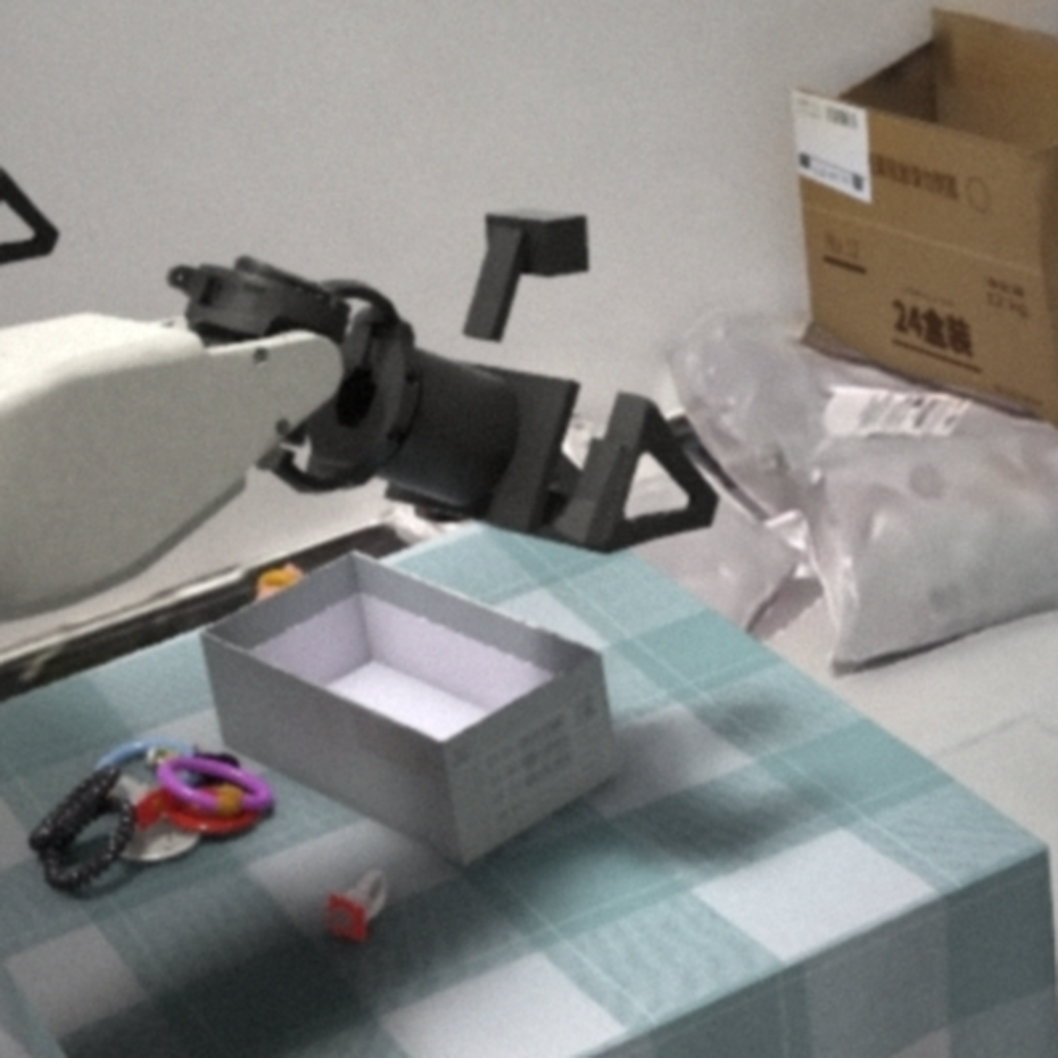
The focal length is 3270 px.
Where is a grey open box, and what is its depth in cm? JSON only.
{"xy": [328, 711], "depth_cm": 152.2}
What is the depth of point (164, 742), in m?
1.609
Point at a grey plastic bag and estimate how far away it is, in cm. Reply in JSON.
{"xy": [1019, 523], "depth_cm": 245.7}
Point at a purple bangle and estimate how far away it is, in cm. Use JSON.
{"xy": [212, 771], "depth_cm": 157.0}
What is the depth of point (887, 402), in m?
2.562
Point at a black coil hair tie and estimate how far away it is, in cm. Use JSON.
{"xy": [48, 832], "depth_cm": 152.1}
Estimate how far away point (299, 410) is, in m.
1.272
